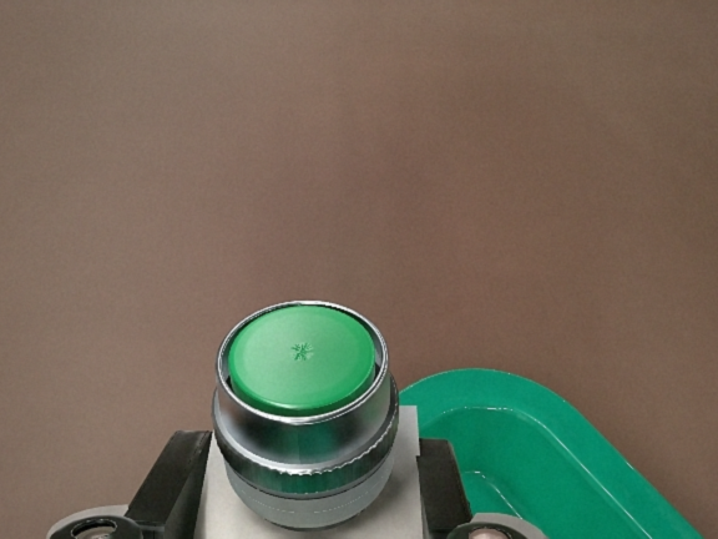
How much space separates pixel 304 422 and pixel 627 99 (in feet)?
1.092

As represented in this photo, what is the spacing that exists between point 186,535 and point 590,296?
22.4cm

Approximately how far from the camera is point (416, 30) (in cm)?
42.3

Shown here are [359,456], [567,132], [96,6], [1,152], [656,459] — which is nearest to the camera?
[359,456]

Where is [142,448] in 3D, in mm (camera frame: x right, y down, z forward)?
(-72, 59, 269)

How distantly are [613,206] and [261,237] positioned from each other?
151mm

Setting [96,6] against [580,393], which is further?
[96,6]

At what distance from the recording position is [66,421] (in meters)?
0.274

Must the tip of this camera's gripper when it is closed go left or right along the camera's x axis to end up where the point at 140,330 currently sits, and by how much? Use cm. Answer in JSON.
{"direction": "left", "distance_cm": 7.3}

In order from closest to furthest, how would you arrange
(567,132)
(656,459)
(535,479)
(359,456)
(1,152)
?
1. (359,456)
2. (535,479)
3. (656,459)
4. (1,152)
5. (567,132)

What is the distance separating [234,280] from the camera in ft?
1.034

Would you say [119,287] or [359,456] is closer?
[359,456]

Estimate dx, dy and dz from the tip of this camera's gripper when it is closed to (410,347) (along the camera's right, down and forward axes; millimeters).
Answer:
(27, -13, 147)

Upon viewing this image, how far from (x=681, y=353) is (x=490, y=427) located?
9.5 centimetres

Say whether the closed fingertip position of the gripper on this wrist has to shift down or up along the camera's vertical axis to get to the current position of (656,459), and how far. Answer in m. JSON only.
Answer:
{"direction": "down", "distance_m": 0.023}

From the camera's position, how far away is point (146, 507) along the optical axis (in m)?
0.117

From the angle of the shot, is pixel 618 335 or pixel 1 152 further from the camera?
pixel 1 152

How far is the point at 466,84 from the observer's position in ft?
1.301

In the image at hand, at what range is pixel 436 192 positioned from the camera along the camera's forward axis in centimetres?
34.9

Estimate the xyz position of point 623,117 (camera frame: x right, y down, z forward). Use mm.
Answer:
(126, -72, 386)

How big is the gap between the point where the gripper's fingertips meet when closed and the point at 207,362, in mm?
147

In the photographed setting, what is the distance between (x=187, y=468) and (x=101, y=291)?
0.194m

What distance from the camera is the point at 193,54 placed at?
40.2cm

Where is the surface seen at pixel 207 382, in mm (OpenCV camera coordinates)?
(-53, 40, 286)

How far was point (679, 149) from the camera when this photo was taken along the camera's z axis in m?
0.374

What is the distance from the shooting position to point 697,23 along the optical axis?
438 millimetres

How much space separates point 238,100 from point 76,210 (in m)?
0.094
